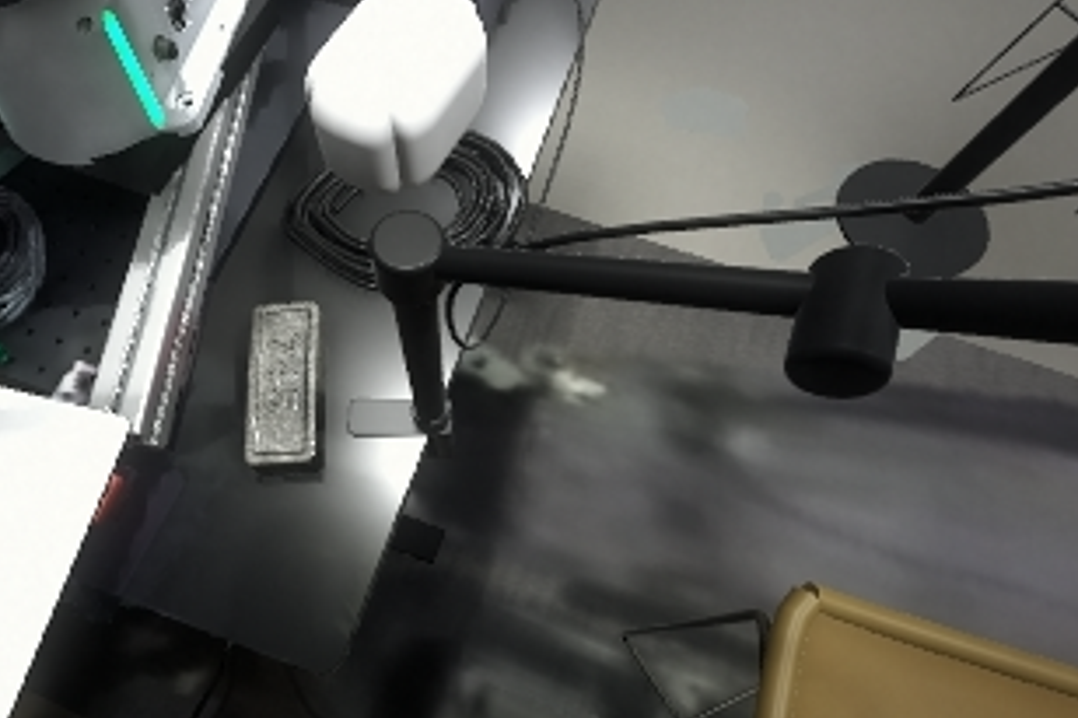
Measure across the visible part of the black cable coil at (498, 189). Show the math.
True size ~ 6.5 cm
Edges: (452, 189), (528, 189)
Size in the image = 528 - 452 = 76 px
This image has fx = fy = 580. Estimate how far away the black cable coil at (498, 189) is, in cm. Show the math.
Distance = focal length * true size / size in the image = 580 * 6.5 / 76 = 49.6 cm
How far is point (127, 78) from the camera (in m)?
0.40
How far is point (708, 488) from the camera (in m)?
1.28
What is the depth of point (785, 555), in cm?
123.1
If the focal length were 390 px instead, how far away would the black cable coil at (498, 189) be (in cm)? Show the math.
Distance = focal length * true size / size in the image = 390 * 6.5 / 76 = 33.4 cm
